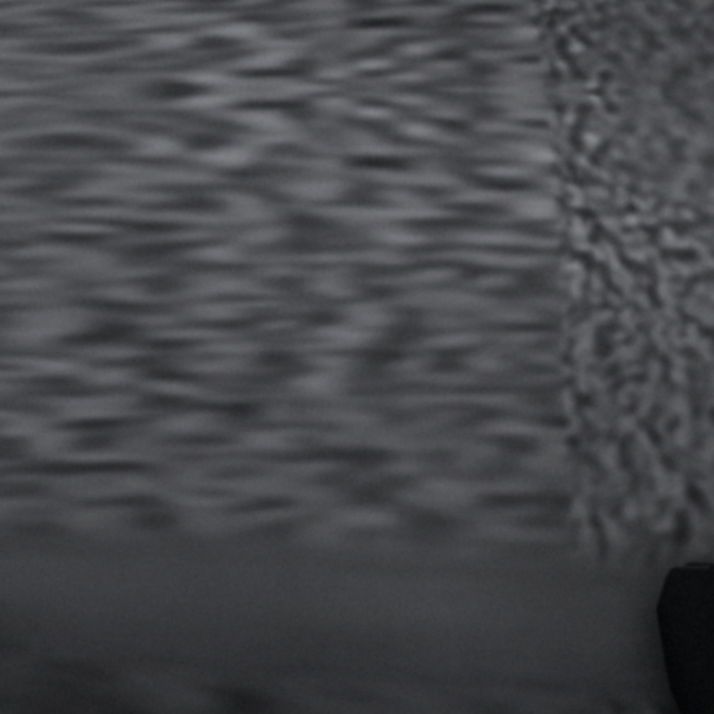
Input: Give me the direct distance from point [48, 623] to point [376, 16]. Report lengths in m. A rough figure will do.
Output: 0.09 m
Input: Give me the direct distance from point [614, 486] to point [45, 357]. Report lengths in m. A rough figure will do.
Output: 0.06 m
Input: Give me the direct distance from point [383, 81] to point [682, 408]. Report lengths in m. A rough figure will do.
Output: 0.05 m
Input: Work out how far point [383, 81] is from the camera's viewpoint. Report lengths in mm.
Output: 121 mm
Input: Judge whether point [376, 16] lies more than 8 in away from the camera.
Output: no
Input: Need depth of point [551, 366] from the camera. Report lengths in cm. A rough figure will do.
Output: 10 cm
